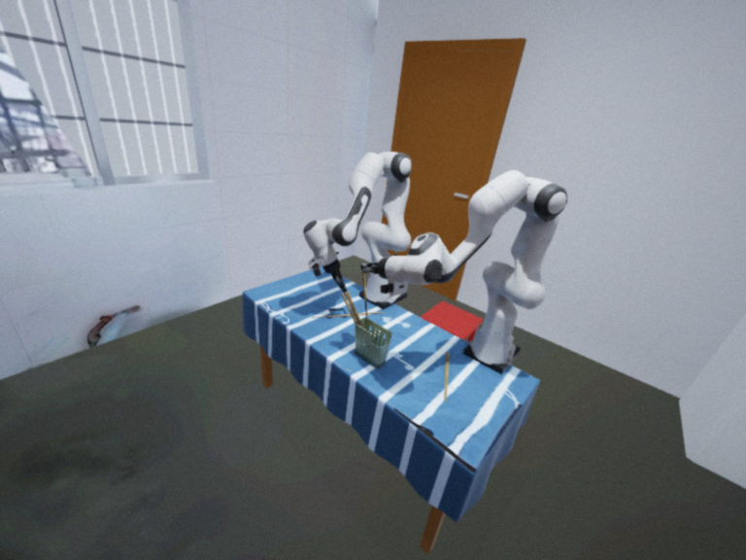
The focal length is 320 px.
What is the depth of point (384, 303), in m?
1.620
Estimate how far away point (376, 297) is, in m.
1.631
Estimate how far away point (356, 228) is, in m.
1.286
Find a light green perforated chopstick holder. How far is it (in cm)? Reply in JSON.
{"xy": [367, 349], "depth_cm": 123.0}
